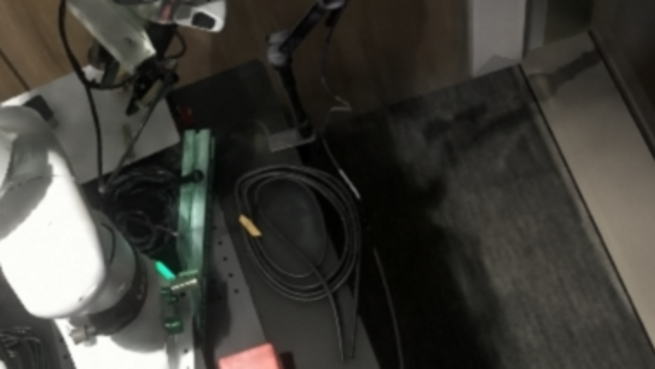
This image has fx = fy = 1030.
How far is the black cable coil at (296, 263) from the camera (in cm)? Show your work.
Actual span ≈ 14.6 cm
Endpoints: (256, 270), (361, 254)
Apparent span = sqrt((361 - 256)^2 + (270 - 254)^2) = 106 px
Distance = focal length * actual span / apparent span = 1030 * 14.6 / 106 = 141.9 cm
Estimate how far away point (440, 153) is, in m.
2.412
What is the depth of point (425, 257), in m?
2.305
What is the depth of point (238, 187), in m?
1.483
